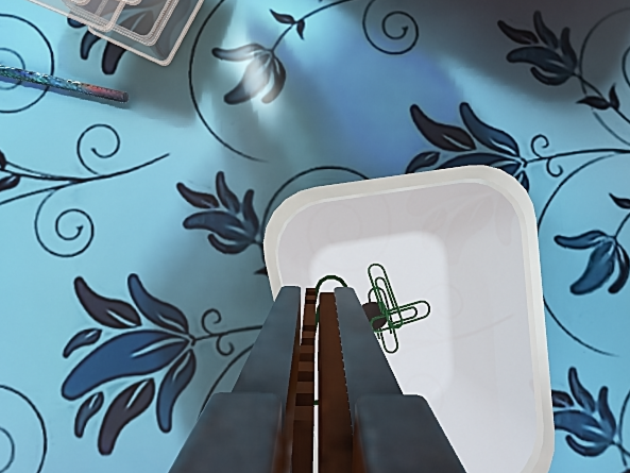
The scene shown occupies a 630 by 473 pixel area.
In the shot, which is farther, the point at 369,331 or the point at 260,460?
the point at 369,331

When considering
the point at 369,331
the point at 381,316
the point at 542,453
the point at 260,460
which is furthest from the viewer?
the point at 381,316

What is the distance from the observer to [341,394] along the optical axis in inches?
1.52

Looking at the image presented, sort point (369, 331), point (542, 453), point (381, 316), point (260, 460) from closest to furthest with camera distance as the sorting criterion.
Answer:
point (260, 460), point (369, 331), point (542, 453), point (381, 316)

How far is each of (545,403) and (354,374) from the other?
0.092 m

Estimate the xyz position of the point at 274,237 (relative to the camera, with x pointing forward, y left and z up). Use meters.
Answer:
(0.105, 0.012, 0.000)

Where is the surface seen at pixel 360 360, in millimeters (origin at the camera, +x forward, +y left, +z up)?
(44, -6, -16)

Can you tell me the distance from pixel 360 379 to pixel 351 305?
0.071 ft

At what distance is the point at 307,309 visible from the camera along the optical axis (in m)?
0.058

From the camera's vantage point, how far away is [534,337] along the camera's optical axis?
10.2cm

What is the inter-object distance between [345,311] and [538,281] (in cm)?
7.7

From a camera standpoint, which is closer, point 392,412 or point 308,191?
point 392,412

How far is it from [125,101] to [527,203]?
0.171 meters

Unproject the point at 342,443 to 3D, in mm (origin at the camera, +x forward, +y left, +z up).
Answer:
(32, -3, -20)

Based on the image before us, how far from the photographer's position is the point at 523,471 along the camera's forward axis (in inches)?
3.93

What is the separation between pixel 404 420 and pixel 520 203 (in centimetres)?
9.9

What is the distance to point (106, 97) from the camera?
0.159m

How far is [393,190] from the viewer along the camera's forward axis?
0.352 ft

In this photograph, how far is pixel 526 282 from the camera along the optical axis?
0.344ft

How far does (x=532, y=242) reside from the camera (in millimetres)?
104

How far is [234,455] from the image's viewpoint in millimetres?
24

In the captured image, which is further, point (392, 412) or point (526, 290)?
point (526, 290)
